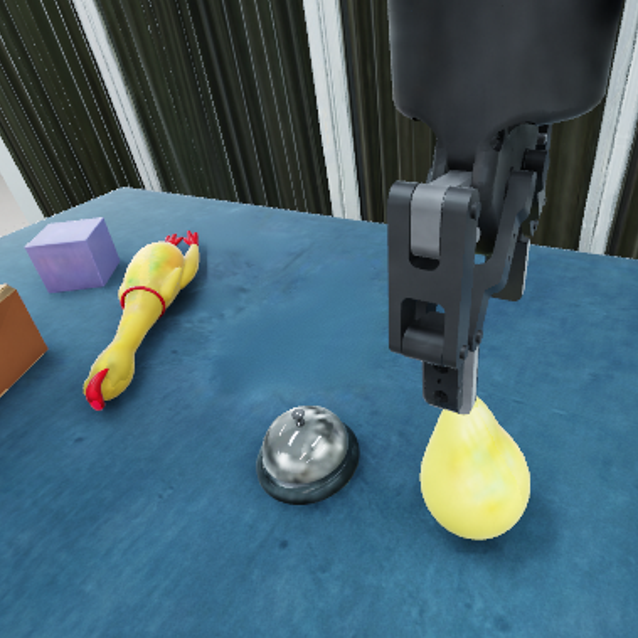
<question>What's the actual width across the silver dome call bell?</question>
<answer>73 millimeters.</answer>
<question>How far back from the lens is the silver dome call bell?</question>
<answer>331 millimeters.</answer>
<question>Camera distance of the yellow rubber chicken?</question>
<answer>522 millimeters.</answer>
